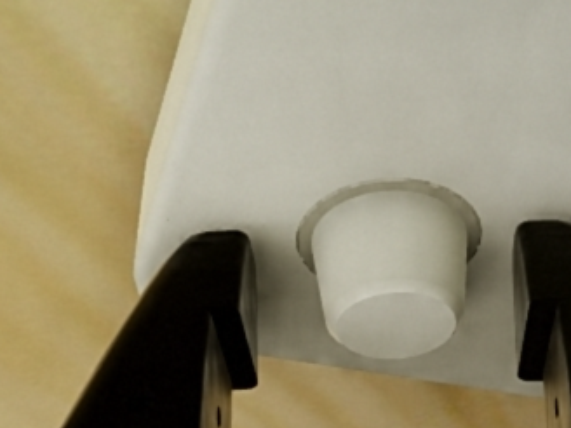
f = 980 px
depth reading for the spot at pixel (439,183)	7.3 cm
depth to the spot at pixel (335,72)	6.4 cm
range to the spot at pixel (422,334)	7.3 cm
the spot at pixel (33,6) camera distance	7.9 cm
